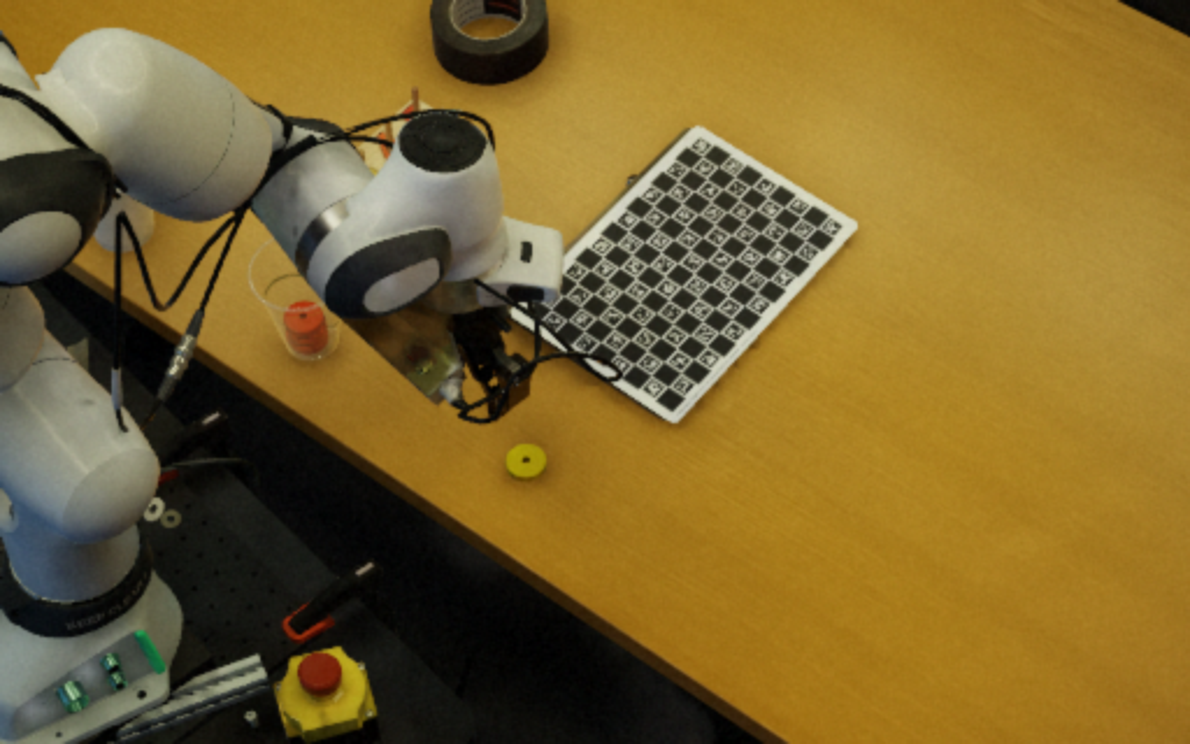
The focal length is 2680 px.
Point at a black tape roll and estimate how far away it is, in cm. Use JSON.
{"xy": [524, 59], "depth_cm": 273.8}
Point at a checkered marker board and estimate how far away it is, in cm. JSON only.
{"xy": [689, 319], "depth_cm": 255.2}
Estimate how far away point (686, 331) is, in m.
2.544
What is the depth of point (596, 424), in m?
2.498
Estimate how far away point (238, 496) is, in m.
2.527
